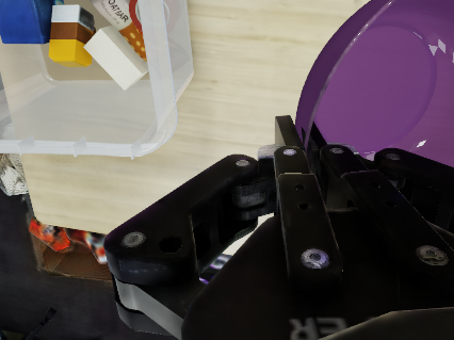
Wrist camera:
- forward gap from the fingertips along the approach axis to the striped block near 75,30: 0.238 metres.
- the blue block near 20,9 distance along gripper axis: 0.233 metres.
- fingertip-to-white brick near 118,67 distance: 0.282 metres.
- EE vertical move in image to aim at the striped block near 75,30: Up.
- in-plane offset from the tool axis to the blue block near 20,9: Left 0.247 metres, up 0.040 metres.
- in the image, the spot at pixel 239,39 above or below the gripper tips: Above.
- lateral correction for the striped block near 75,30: Left 0.198 metres.
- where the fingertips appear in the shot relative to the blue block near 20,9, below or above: Below.
